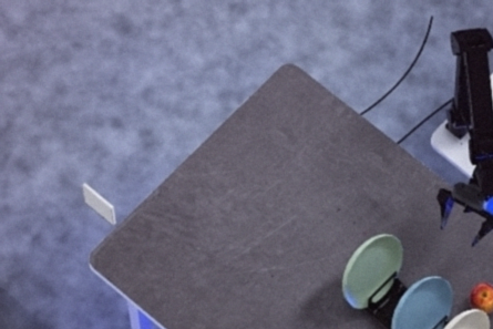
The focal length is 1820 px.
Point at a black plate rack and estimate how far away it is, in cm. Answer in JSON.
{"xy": [397, 290], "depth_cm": 447.9}
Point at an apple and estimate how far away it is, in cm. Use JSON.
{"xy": [481, 298], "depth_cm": 444.4}
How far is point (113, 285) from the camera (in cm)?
446.8
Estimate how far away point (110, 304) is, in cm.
526.1
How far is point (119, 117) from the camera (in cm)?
549.9
